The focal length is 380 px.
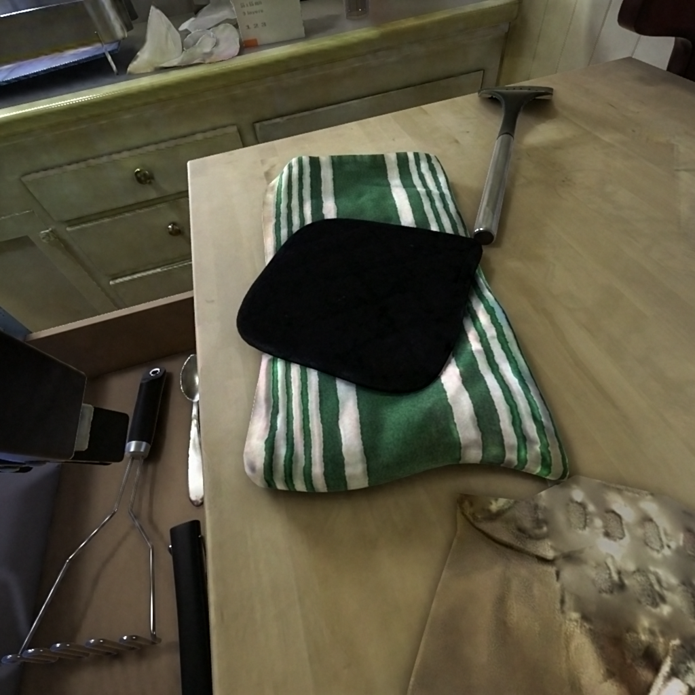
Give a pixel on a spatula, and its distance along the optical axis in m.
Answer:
(497, 178), 0.360 m

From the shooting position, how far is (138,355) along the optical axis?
0.518m

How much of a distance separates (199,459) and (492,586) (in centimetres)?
34.3

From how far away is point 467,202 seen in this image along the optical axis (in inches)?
14.78

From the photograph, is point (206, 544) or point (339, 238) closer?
point (206, 544)

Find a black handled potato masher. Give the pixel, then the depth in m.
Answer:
(142,438), 0.430 m

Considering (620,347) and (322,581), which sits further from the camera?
(620,347)

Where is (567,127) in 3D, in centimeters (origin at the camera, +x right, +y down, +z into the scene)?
(26.1, -26.1, 44.4)

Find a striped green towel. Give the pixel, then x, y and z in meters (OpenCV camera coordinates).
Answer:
(311, 452), at (-0.020, 0.060, 0.214)

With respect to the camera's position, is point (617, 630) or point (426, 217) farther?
point (426, 217)

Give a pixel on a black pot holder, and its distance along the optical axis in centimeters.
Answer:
[315,293], 27.5 centimeters

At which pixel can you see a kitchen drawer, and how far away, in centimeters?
[75,201], 85.0 centimeters

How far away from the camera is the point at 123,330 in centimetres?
47.9

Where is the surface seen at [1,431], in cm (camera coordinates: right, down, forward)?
(-7.8, 1.9, 8.5)

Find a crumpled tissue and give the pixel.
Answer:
(165,39)

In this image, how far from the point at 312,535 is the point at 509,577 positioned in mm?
102

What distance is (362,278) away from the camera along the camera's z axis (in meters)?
0.276

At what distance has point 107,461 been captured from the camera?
0.497ft

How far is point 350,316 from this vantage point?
0.851ft

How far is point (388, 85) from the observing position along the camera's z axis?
2.842 ft

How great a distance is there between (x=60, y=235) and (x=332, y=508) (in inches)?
41.23

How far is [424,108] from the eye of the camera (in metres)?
0.514

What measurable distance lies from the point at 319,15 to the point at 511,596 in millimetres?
1159
